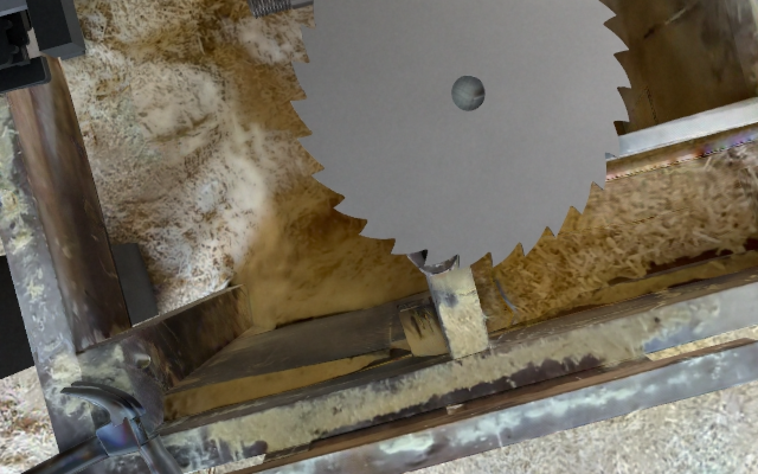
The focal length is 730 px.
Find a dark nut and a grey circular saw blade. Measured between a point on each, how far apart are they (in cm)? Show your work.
Dark nut: pixel (419, 256), depth ≈ 64.6 cm
Grey circular saw blade: pixel (473, 159), depth ≈ 63.9 cm
Difference across the image ≈ 9.7 cm
Depth difference = 64.6 - 63.9 = 0.7 cm
Straight-line distance = √(difference across the image² + depth difference²) = √(9.7² + 0.7²) = 9.7 cm
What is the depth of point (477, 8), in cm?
62.6
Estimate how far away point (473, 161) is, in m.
0.639
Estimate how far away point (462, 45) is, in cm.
62.7
